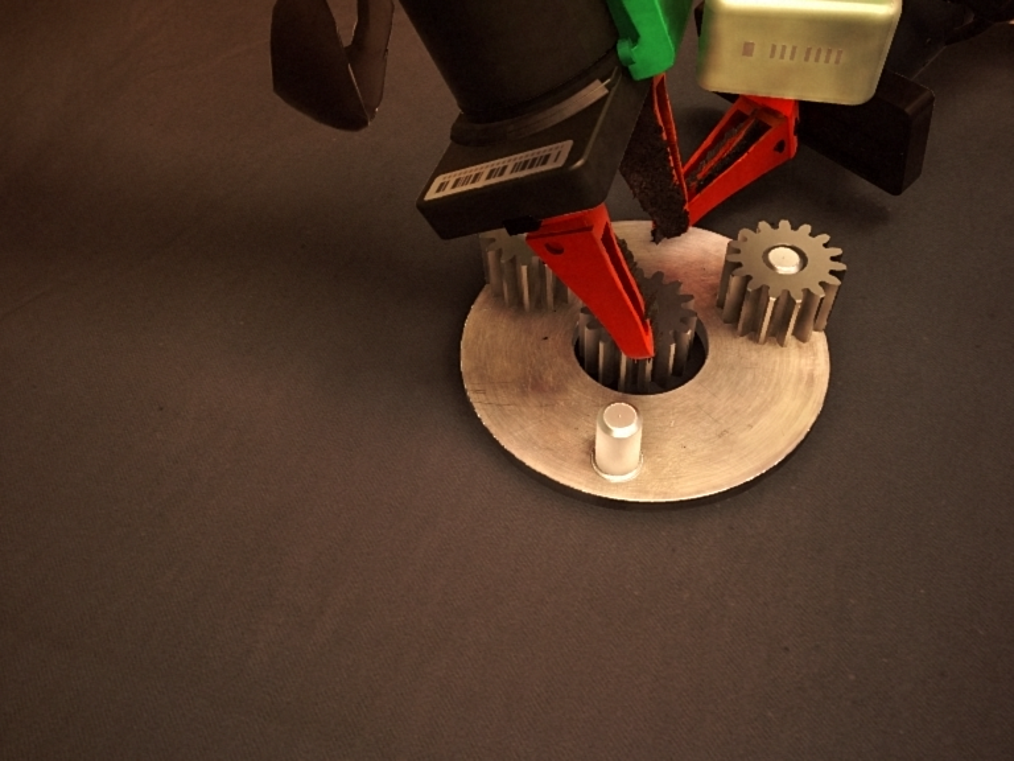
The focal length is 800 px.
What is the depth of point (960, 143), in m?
0.373
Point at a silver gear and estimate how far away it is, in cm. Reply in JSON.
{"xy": [821, 274], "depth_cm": 28.4}
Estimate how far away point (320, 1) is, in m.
0.159
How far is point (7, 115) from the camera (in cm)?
45.0
